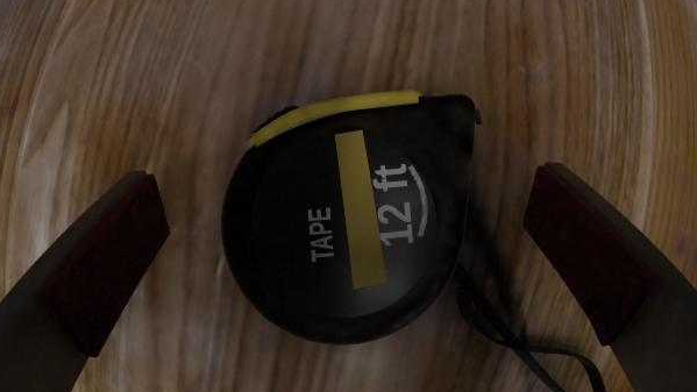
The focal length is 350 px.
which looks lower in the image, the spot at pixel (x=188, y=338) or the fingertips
In the image, the spot at pixel (x=188, y=338) appears lower than the fingertips.
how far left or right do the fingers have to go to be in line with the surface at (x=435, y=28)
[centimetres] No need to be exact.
Taken left-right from the claw, the surface at (x=435, y=28) is located 3 cm to the right.
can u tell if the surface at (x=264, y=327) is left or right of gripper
Measured against the claw, the surface at (x=264, y=327) lies left.
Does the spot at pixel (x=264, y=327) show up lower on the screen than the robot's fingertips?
Yes.
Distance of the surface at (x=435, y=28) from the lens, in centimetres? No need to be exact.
The distance from the camera to the surface at (x=435, y=28) is 11 cm.
